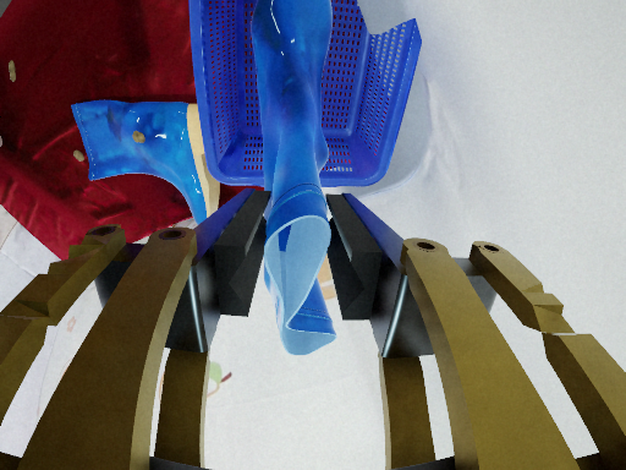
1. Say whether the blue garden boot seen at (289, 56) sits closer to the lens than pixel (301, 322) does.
no
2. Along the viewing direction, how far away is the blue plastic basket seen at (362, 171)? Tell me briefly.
The depth is 42.6 cm.
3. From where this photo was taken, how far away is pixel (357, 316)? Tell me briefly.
Around 7.2 cm.
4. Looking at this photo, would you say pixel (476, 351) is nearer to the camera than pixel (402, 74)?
yes
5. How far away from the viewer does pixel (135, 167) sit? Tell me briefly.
Its depth is about 42.9 cm.
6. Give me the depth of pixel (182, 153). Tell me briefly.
Estimated at 39.7 cm.
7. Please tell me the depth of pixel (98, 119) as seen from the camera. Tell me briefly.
The depth is 36.7 cm.
